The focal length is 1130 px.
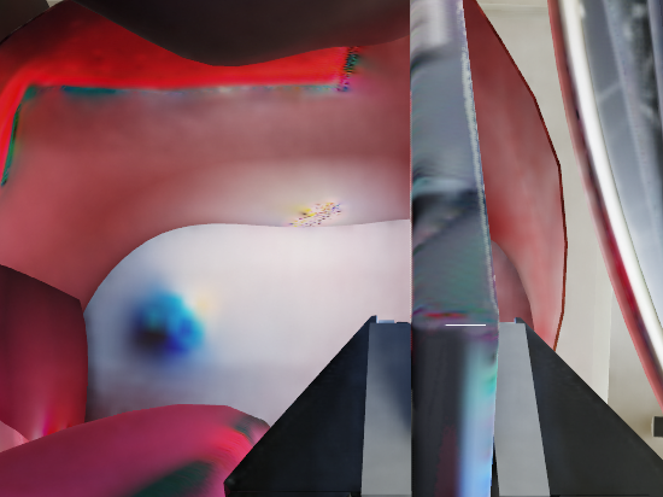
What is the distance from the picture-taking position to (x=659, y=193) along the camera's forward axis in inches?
11.96

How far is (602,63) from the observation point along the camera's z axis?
30.7 cm

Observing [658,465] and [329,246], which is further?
[329,246]

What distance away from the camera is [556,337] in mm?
412

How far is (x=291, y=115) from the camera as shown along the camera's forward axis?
56.6 centimetres

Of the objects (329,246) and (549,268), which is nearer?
(549,268)

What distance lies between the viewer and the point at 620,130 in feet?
1.00

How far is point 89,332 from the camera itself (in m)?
0.67

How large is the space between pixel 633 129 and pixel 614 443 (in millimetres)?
181

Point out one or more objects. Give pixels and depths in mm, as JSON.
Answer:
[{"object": "phone", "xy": [439, 173], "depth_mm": 161}]

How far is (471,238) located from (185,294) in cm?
53.5

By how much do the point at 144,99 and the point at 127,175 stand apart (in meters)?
0.07

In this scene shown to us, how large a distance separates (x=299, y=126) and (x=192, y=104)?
0.06 meters

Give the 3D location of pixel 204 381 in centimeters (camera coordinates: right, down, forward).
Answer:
(-7.5, 7.8, 66.7)

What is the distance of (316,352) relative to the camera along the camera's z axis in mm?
664

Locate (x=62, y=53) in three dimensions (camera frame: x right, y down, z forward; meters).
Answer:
(-0.114, -0.082, 0.497)

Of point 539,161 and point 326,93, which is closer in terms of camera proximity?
point 539,161

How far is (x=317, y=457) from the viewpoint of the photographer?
0.458 feet
